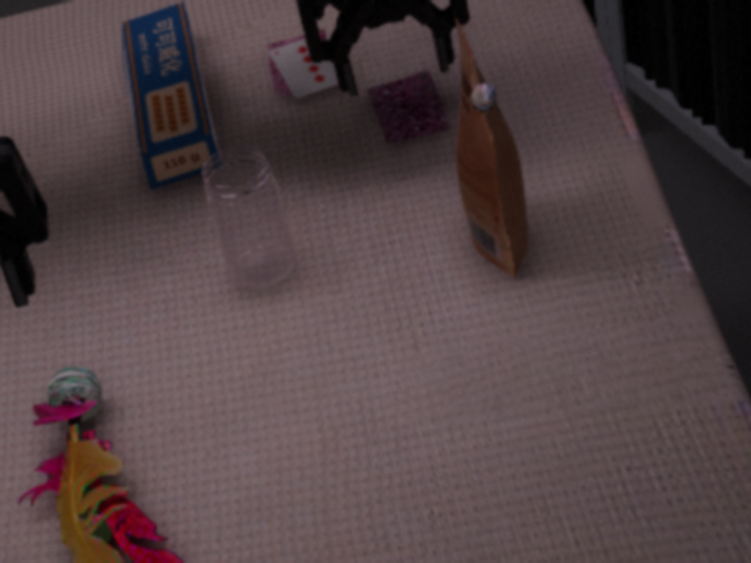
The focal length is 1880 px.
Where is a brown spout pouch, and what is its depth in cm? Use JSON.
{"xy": [505, 202], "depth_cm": 142.6}
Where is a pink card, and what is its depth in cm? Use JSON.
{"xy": [394, 108], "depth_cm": 164.6}
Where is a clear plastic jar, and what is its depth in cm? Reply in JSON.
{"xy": [253, 227], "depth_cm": 146.2}
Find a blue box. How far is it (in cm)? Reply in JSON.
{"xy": [159, 34], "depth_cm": 174.4}
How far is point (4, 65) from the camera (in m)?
1.833
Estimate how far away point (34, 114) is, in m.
1.760
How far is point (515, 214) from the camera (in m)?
1.442
